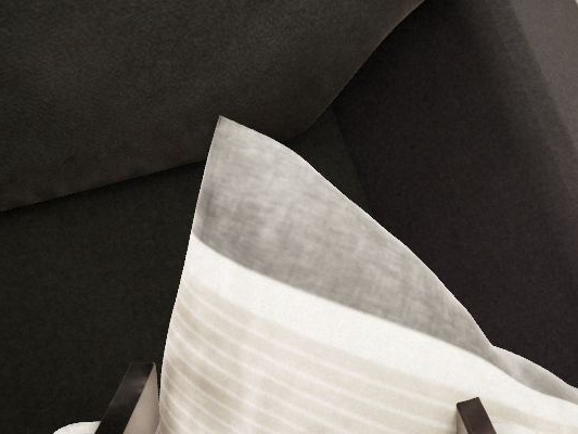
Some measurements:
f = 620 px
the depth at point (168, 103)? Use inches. 15.3
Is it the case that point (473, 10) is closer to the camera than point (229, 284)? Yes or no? No
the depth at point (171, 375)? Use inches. 7.3
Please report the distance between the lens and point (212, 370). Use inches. 6.8
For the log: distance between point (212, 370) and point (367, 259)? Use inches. 2.1
